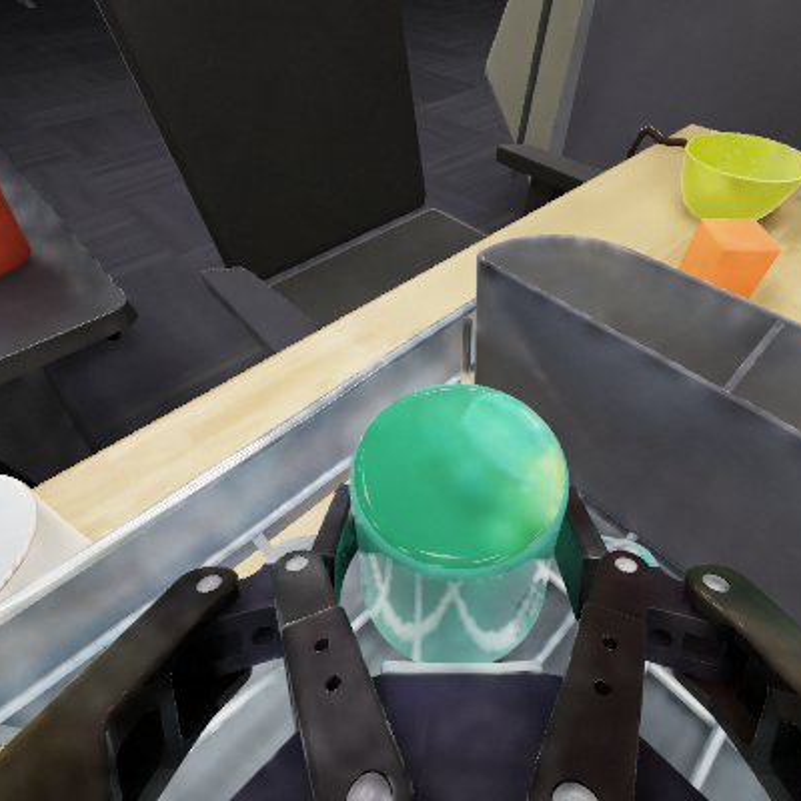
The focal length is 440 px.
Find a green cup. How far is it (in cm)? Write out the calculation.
Location: (497, 473)
Endpoints: (354, 523), (560, 523)
Span in pixels = 560 − 354 = 206 px
Physical span ≈ 5.0 cm
Distance from the camera = focal length × physical span ÷ span in pixels = 440 × 5.0 ÷ 206 = 10.7 cm
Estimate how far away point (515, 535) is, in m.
0.103
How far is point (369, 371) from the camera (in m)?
0.171
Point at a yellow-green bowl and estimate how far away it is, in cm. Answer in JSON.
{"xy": [745, 167], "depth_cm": 50.1}
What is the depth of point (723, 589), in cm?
9.5
